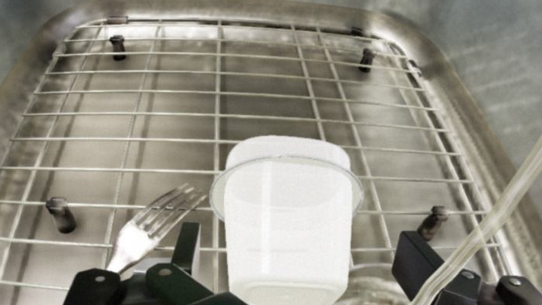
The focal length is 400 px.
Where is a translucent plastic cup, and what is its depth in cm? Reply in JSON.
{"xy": [263, 212], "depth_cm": 15.7}
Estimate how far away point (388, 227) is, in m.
0.26
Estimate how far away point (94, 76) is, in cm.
33.3
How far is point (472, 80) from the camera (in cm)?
29.0
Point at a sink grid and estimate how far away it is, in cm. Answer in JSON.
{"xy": [435, 221], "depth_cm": 23.0}
